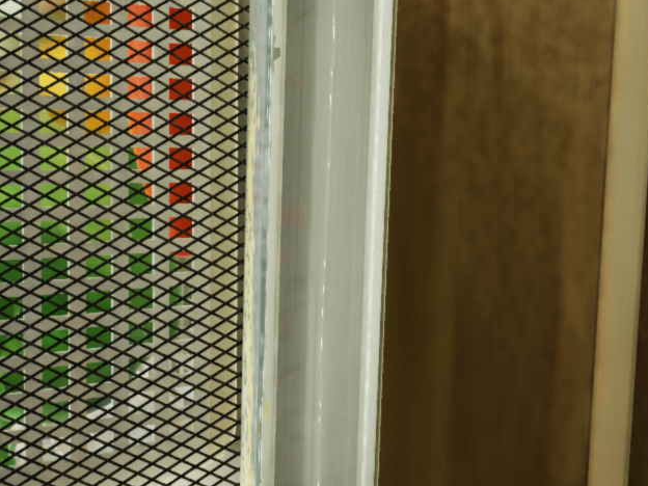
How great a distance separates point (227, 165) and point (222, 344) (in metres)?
0.056

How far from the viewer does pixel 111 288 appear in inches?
13.65

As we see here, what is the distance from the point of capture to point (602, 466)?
17.7 centimetres

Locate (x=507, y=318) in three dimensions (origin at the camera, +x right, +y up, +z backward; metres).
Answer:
(0.030, -0.012, -0.196)

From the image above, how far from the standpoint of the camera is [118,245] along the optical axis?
0.347 meters

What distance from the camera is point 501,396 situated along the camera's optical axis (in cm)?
19.9

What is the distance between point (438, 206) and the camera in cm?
21.7

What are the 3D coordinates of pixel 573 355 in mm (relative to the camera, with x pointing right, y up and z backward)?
(37, -17, -179)

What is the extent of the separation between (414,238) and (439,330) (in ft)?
0.063

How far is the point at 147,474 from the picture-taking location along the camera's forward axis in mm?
362

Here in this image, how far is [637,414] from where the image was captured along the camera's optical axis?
19.1cm

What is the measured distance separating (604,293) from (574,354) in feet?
0.037

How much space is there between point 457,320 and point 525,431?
0.027 meters

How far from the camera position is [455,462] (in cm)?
21.4

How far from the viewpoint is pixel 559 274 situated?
182mm

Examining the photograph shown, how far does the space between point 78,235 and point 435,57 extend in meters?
0.156

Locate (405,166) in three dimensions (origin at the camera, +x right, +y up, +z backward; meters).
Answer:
(0.016, 0.015, -0.229)

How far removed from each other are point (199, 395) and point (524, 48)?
20.8 centimetres
